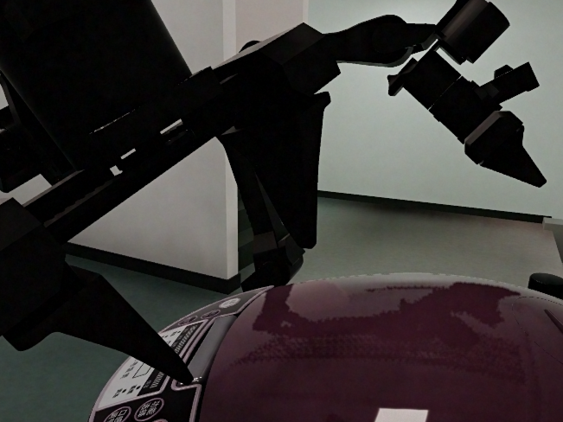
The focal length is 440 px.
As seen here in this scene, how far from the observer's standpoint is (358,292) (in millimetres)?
318

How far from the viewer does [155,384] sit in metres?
0.257

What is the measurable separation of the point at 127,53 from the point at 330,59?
0.096 metres

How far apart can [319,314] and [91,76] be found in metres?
0.208

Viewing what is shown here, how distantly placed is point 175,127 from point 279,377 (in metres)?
0.139

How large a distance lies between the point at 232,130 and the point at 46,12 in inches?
4.45

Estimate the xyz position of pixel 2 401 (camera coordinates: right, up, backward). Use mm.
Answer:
(-1034, -707, -1634)

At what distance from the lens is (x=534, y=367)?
215 mm

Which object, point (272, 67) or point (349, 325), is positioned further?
point (349, 325)

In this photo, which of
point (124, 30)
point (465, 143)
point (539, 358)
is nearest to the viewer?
point (124, 30)

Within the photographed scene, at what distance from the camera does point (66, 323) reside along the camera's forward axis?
0.129m

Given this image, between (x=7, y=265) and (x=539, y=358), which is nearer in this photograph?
(x=7, y=265)

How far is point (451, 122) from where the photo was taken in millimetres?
537

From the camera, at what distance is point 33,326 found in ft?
0.404

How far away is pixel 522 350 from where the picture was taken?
229mm

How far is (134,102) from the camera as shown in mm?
144

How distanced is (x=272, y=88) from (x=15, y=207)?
121 millimetres

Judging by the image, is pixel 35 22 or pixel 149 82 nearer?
pixel 35 22

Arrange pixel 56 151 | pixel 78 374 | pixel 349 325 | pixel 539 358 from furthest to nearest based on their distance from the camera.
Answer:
pixel 78 374
pixel 349 325
pixel 539 358
pixel 56 151

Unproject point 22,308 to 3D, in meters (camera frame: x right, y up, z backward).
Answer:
(-0.070, -0.026, -0.120)

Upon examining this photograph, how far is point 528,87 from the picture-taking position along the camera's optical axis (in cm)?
49.7

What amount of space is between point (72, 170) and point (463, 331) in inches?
9.02

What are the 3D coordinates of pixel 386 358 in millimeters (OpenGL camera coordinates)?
(56, -79, -232)
